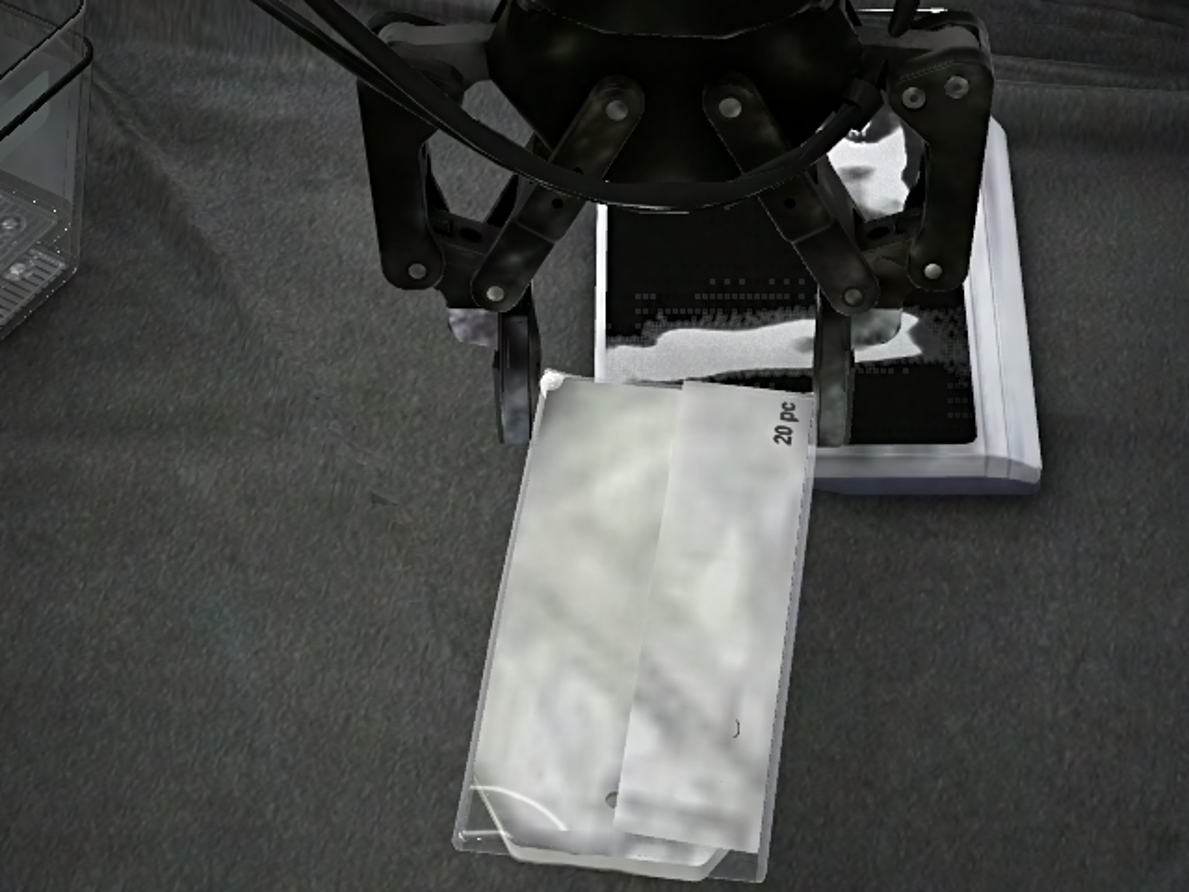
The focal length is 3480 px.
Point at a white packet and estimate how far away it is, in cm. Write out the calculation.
Position in the image: (679, 712)
Opposite edges: (496, 606), (792, 642)
Apparent size = √((792 - 496)² + (642 - 606)²) = 298 px
True size ≈ 6.7 cm
Distance = focal length · true size / apparent size = 3480 · 6.7 / 298 = 78.2 cm
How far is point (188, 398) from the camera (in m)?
0.970
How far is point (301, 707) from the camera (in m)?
0.888
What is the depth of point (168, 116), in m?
1.055
